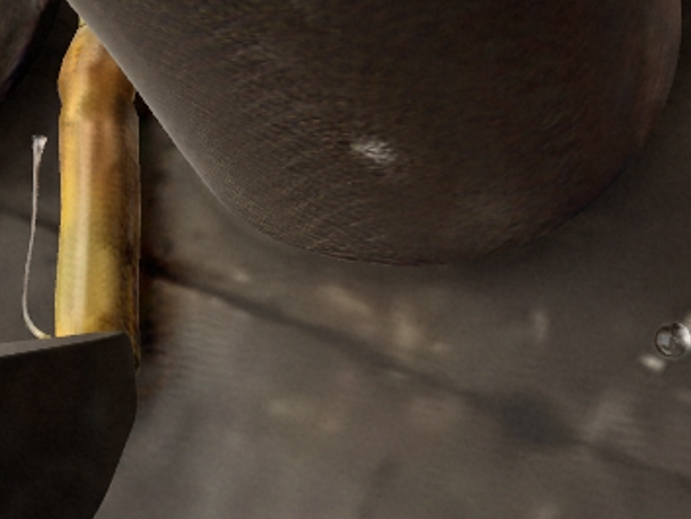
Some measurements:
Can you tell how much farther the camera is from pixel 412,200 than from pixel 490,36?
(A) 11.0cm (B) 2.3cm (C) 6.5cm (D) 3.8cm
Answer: (D)
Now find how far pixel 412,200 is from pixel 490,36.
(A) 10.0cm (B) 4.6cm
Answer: (B)
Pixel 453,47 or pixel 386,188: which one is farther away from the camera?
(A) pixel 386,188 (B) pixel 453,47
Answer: (A)
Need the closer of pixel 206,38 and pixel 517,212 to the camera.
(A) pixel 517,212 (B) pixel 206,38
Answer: (B)
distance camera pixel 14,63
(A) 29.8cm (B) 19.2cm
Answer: (A)
